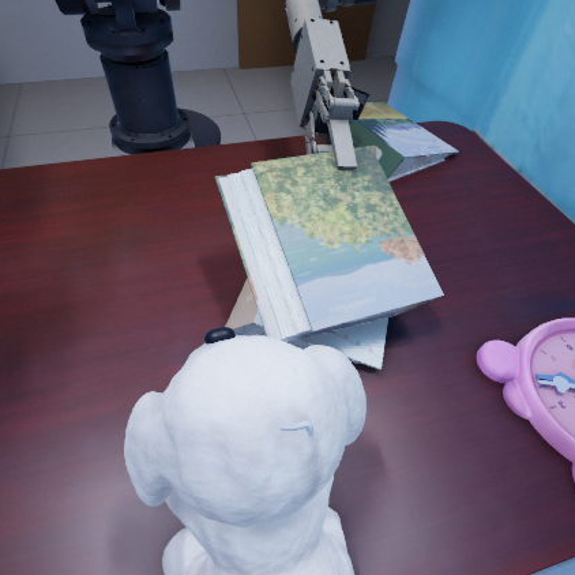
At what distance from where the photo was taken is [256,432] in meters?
0.150

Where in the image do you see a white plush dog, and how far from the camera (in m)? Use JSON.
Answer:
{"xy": [232, 485], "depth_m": 0.151}

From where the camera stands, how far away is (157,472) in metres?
0.167

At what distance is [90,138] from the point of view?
1.979 meters

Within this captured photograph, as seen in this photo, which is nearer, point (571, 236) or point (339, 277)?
point (339, 277)

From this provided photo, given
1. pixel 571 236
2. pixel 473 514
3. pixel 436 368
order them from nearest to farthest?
pixel 473 514, pixel 436 368, pixel 571 236

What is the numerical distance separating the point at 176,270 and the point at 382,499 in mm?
323

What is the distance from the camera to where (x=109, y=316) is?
1.347 feet

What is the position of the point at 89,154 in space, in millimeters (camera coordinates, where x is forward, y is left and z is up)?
(1888, 959, 638)

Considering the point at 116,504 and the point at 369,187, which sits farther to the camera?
the point at 369,187

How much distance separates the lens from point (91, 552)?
0.898 feet

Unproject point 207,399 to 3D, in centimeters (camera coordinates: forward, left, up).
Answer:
(15.7, 3.3, -4.7)

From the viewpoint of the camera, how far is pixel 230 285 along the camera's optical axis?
1.475ft

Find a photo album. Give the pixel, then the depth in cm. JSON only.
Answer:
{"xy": [349, 269], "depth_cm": 36.4}

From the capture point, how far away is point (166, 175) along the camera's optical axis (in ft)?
1.898

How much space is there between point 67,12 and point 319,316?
0.534 m

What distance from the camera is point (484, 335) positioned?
426 mm

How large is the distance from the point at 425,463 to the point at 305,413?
230mm

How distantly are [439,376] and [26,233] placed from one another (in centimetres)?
51.5
